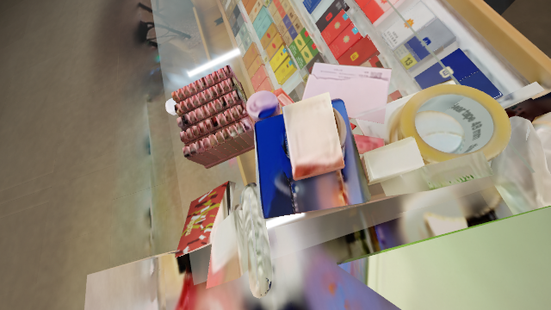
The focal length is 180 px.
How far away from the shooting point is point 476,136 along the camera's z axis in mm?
225

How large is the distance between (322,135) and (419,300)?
0.511 feet

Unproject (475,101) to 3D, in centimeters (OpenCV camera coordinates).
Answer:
(24.0, -6.5, 21.5)

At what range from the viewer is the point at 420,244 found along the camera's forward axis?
0.437ft

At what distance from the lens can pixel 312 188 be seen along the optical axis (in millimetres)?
204

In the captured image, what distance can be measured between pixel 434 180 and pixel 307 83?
237mm

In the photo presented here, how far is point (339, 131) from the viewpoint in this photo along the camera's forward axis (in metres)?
0.199

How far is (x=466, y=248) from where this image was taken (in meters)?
0.108

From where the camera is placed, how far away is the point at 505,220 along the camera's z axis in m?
0.092

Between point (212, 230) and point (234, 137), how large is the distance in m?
0.130

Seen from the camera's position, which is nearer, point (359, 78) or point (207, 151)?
point (207, 151)

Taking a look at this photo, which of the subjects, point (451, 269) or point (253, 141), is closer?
point (451, 269)

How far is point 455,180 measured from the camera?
0.482 ft

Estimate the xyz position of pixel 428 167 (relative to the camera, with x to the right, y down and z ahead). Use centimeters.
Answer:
(13.1, 1.1, 15.4)

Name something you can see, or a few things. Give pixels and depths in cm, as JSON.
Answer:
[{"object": "shiny packet", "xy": [262, 273], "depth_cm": 23.5}]

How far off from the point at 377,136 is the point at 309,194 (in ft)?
0.492

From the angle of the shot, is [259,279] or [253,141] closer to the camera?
[259,279]

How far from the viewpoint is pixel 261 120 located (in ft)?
0.803
